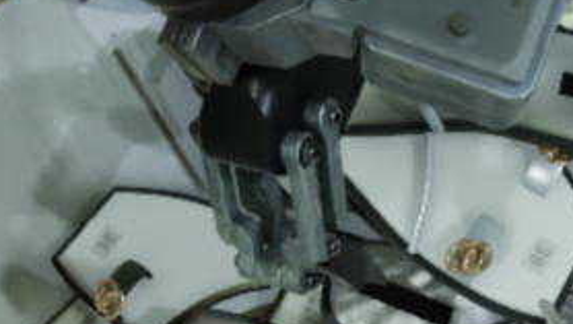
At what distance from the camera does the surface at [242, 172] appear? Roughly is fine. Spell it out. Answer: Twenty-eight centimetres.
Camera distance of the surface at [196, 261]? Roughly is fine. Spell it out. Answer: Fifty-five centimetres.
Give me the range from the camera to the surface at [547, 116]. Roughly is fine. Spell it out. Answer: Forty-four centimetres.
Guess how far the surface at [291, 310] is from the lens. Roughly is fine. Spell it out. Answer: Fifty-one centimetres.
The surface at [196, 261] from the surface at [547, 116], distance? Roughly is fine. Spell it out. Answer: Twenty-two centimetres.
